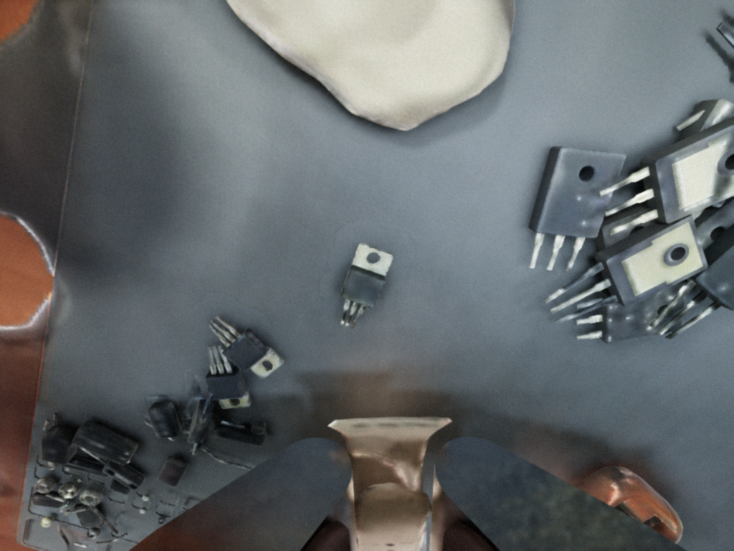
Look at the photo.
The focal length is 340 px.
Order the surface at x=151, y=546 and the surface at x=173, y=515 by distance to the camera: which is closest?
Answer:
surface at x=151, y=546
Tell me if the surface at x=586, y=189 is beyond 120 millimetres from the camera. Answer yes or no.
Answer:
No
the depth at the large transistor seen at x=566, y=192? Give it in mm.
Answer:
81
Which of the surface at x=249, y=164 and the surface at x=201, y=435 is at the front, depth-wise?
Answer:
surface at x=249, y=164
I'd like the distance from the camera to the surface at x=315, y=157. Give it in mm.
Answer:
84
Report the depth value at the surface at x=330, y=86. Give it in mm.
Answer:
67
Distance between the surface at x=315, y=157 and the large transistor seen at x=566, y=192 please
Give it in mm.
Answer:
62
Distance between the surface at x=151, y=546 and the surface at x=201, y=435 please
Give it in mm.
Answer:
41
